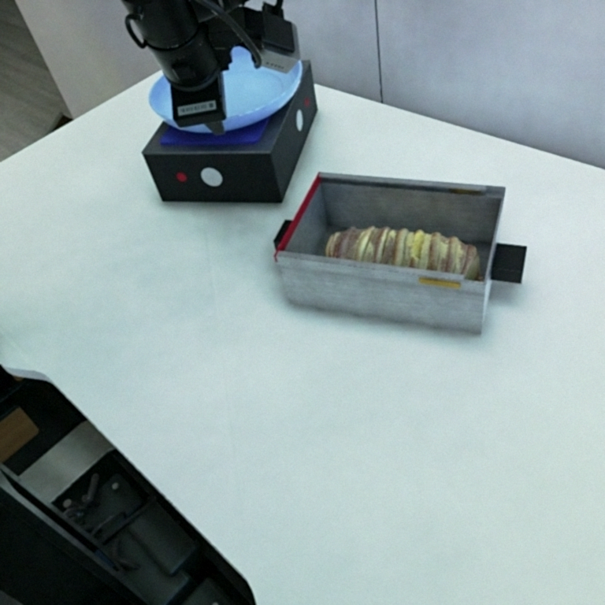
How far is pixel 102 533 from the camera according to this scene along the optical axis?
569mm

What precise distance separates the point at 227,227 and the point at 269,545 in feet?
1.266

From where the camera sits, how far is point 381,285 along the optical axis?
20.99 inches

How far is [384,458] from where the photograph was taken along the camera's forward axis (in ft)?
1.543

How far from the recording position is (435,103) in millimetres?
785

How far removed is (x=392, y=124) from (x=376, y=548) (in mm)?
568

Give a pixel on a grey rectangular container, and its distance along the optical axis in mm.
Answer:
(428, 198), 594 mm

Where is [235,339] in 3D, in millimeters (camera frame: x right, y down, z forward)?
(-67, 37, 581)

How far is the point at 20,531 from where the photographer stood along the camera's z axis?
0.365 metres

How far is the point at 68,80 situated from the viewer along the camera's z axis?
70.36 inches

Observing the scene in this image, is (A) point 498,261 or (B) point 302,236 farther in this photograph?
(B) point 302,236

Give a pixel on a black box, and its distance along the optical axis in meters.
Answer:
(273, 152), 0.673 meters

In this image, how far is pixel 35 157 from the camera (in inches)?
35.26

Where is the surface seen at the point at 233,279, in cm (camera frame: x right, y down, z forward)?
(-7.5, -2.5, 64.0)

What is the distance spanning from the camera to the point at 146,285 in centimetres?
65.6

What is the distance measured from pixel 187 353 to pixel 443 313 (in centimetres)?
24.9

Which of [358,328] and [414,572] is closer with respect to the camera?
[414,572]

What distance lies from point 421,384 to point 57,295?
42.3cm

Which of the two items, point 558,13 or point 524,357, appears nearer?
point 524,357
